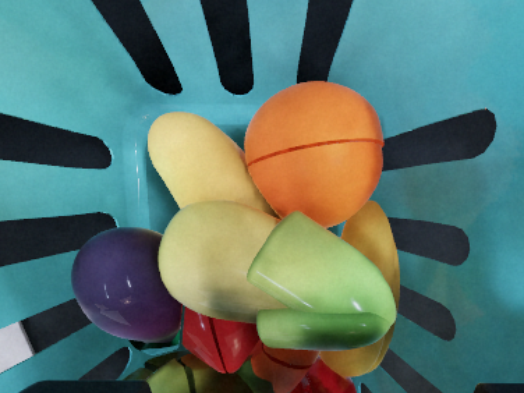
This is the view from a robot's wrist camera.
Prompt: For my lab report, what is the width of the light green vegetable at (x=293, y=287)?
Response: I'd estimate 3.7 cm.

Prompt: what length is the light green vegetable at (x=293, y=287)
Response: I make the light green vegetable at (x=293, y=287) about 7.8 cm.

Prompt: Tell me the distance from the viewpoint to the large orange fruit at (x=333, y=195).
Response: It's roughly 10.9 cm from the lens.

